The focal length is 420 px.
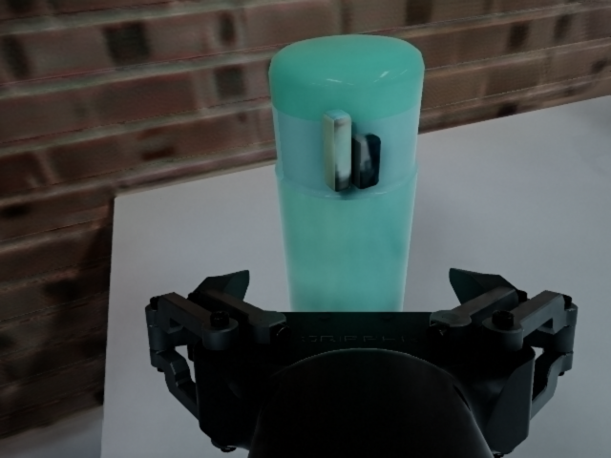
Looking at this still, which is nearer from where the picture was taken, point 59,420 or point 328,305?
point 328,305

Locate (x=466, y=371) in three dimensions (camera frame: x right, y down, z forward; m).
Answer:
(0.039, 0.034, 0.101)

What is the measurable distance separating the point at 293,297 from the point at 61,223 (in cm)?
44.5

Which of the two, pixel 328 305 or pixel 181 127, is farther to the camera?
pixel 181 127

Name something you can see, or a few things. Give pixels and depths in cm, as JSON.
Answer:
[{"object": "teal water bottle", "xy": [335, 93], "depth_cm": 14.3}]

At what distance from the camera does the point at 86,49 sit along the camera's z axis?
44.8 cm

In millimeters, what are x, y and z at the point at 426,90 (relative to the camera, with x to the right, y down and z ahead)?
(181, -208, 627)

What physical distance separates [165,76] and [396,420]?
506mm

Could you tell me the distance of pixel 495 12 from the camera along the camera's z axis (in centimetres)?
60.0

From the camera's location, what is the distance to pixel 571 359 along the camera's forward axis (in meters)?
0.14

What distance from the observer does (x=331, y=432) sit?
0.06 m

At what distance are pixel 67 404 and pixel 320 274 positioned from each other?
710 millimetres

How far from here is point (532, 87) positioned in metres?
0.70

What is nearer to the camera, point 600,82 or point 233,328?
point 233,328

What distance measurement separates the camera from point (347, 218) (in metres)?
0.17

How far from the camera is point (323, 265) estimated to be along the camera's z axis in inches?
7.43

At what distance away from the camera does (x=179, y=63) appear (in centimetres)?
49.1

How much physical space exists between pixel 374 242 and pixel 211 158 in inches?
16.96
